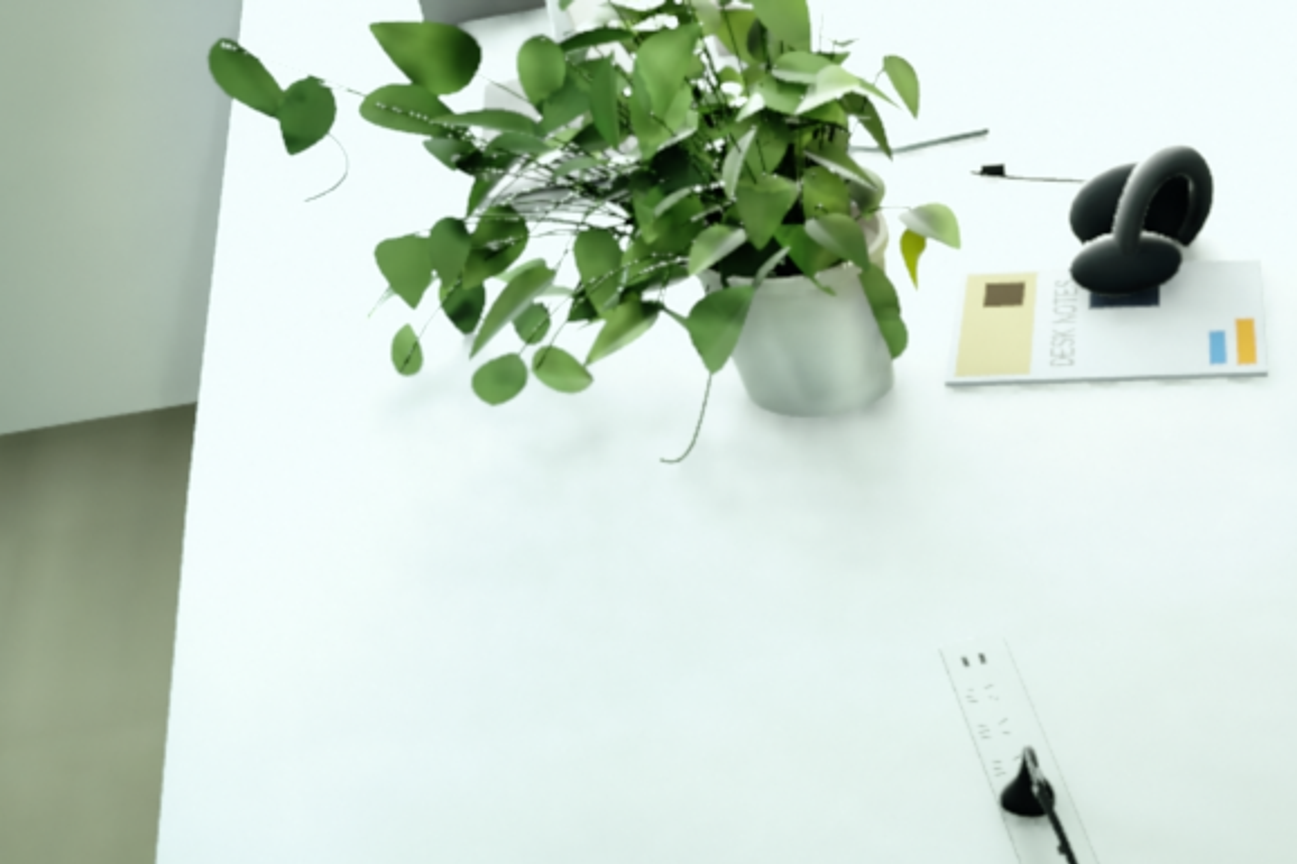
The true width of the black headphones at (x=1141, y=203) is twelve centimetres.
